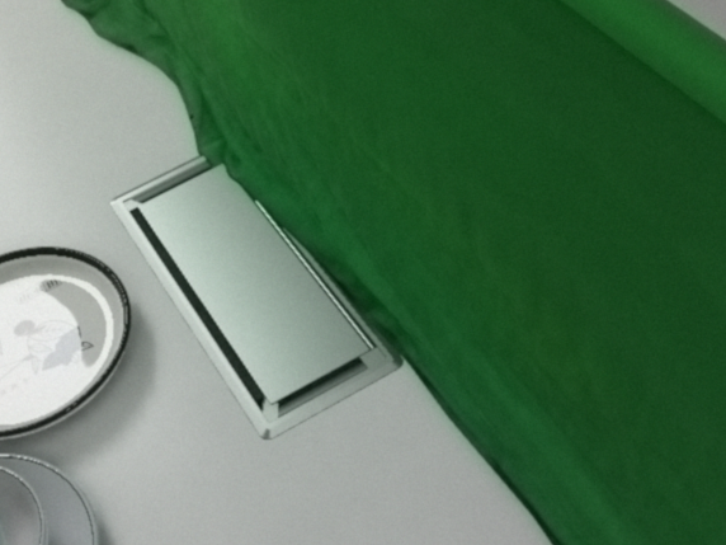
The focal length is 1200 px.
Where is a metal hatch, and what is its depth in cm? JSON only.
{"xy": [283, 304], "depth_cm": 94.4}
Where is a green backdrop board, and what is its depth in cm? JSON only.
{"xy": [527, 135], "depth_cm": 58.9}
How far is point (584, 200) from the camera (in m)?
0.564
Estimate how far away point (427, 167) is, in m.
0.721
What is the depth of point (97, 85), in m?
1.184
